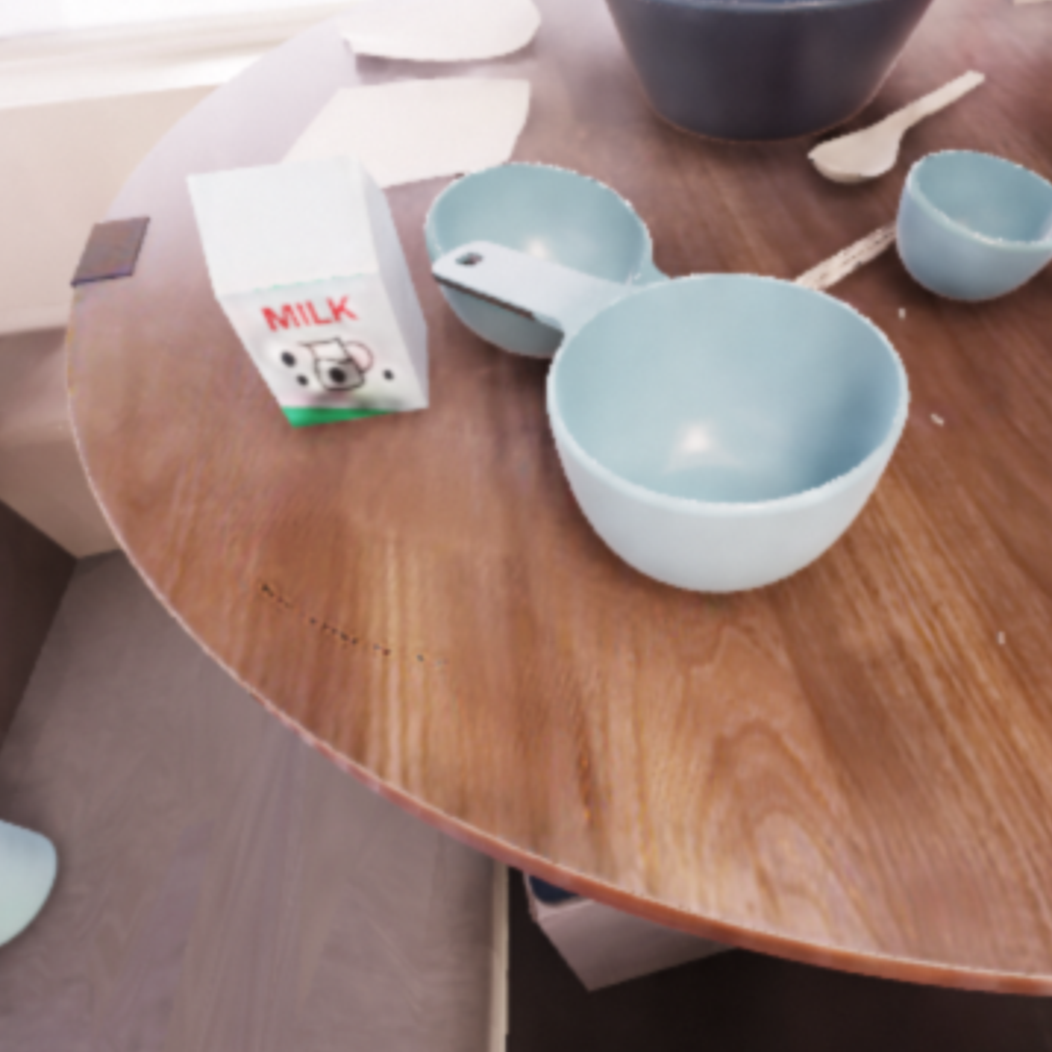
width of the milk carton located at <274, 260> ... 0.065 m
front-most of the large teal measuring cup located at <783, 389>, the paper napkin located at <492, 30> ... the large teal measuring cup
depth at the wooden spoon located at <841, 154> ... 0.347 m
